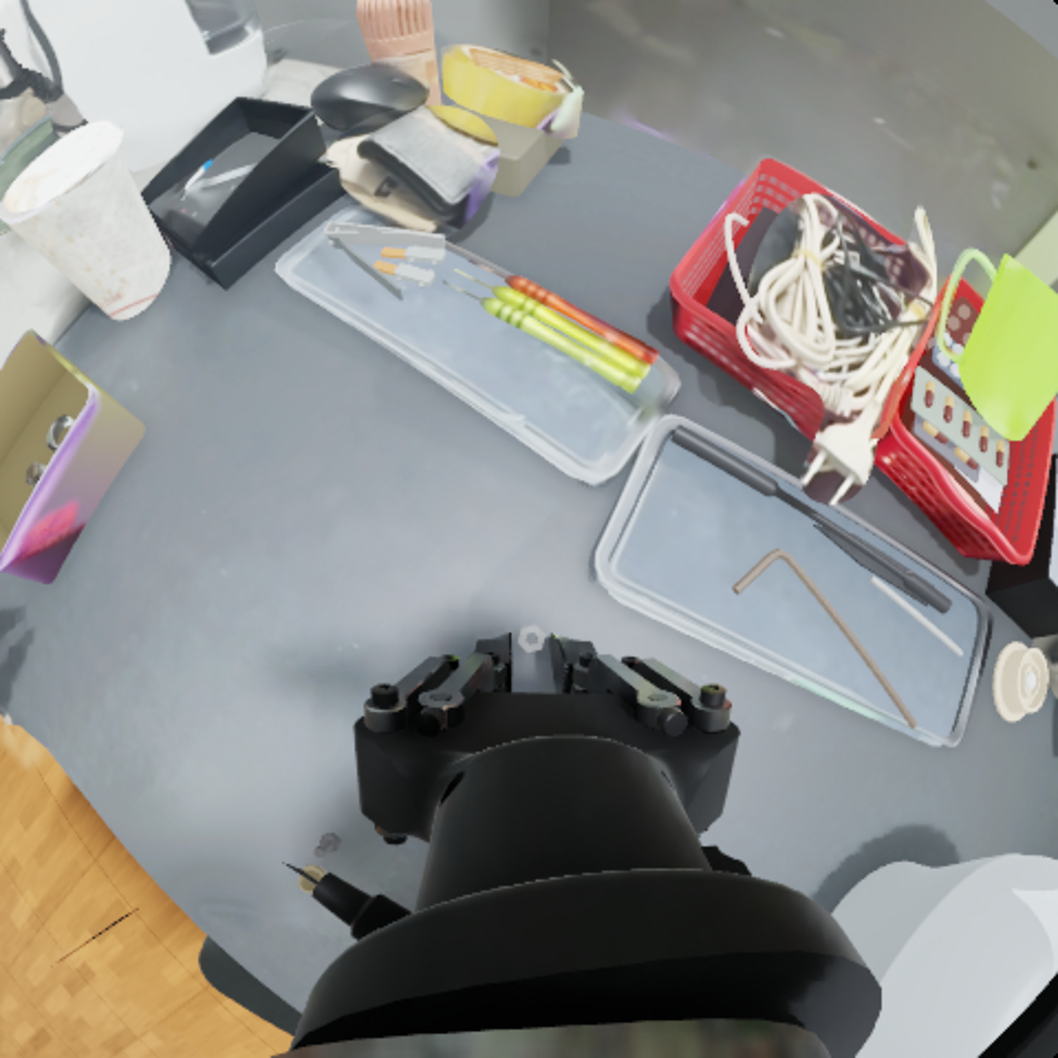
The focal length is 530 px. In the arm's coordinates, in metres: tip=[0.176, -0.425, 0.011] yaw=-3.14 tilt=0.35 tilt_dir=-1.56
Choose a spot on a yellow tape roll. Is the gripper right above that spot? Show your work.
Yellow tape roll: at (538, 98)
Where the gripper would land: (529, 640)
Offset right in the image ≈ 0.007 m
Offset up in the image ≈ 0.325 m
Image right, in the arm's axes = (cos(yaw), sin(yaw)) = (cos(-3.14), sin(-3.14)) = (-1.000, -0.002)
Image up, in the arm's axes = (-sin(yaw), cos(yaw)) = (0.002, -1.000)
Move = offset right × image right + offset up × image up = 0.007 × (-1.000, -0.002) + 0.325 × (0.002, -1.000) = (-0.006, -0.325) m
Goal = tip + move = (0.176, -0.425) + (-0.006, -0.325) = (0.170, -0.750) m
Length of the move = √((-0.006)² + (-0.325)²) = 0.325 m
Lined up (within 0.02 m)? 0.325 ≥ 0.02, so no
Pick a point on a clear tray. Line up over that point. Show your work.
Clear tray: at (702, 527)
Where the gripper would land: (529, 640)
Offset right in the image ≈ 0.084 m
Offset up in the image ≈ 0.053 m
Image right, in the arm's axes = (cos(yaw), sin(yaw)) = (cos(-3.14), sin(-3.14)) = (-1.000, -0.002)
Image up, in the arm's axes = (-sin(yaw), cos(yaw)) = (0.002, -1.000)
Move = offset right × image right + offset up × image up = 0.084 × (-1.000, -0.002) + 0.053 × (0.002, -1.000) = (-0.084, -0.053) m
Goal = tip + move = (0.176, -0.425) + (-0.084, -0.053) = (0.092, -0.478) m
Length of the move = √((-0.084)² + (-0.053)²) = 0.099 m
Already lined up (within 0.02 m)? 0.099 ≥ 0.02, so no
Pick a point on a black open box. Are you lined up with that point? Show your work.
Black open box: at (201, 210)
Where the gripper would land: (529, 640)
Offset right in the image ≈ -0.231 m
Offset up in the image ≈ 0.276 m
Image right, in the arm's axes = (cos(yaw), sin(yaw)) = (cos(-3.14), sin(-3.14)) = (-1.000, -0.002)
Image up, in the arm's axes = (-sin(yaw), cos(yaw)) = (0.002, -1.000)
Move = offset right × image right + offset up × image up = -0.231 × (-1.000, -0.002) + 0.276 × (0.002, -1.000) = (0.232, -0.276) m
Goal = tip + move = (0.176, -0.425) + (0.232, -0.276) = (0.408, -0.701) m
Length of the move = √(0.232² + (-0.276)²) = 0.361 m
Lined up (within 0.02 m)? 0.361 ≥ 0.02, so no
